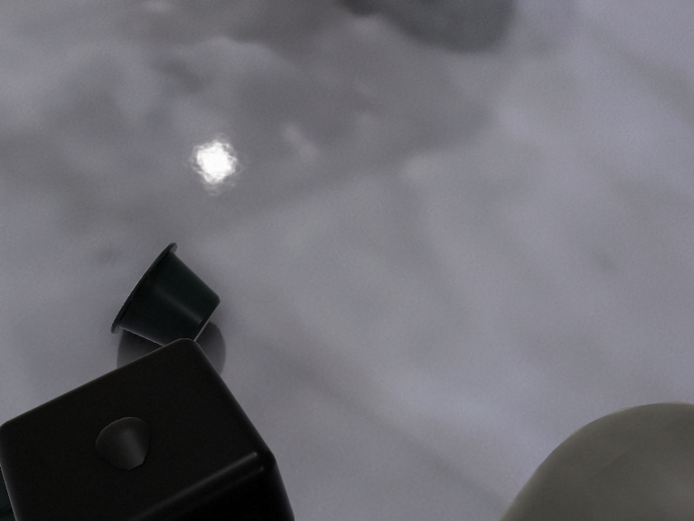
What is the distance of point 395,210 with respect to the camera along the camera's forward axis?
345 millimetres

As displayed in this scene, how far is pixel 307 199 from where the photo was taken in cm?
34.4

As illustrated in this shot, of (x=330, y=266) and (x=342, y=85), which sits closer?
(x=330, y=266)

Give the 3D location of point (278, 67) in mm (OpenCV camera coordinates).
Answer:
(-31, -87, 379)

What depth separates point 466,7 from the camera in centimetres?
40.8

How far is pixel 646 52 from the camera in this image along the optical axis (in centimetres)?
40.3

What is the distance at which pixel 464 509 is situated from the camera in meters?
0.286

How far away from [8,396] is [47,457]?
161 millimetres

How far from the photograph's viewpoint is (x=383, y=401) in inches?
11.93

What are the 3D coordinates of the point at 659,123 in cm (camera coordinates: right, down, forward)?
(14.2, -6.2, 38.1)

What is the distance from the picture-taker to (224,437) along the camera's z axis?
143 millimetres

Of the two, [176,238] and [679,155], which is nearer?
[176,238]

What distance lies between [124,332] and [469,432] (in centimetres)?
13.1

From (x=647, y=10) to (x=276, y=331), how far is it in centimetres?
25.4

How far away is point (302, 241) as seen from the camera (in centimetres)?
33.4

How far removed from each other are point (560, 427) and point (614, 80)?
0.176 meters

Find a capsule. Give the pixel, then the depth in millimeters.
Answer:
(187, 298), 287 millimeters

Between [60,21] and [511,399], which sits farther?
[60,21]
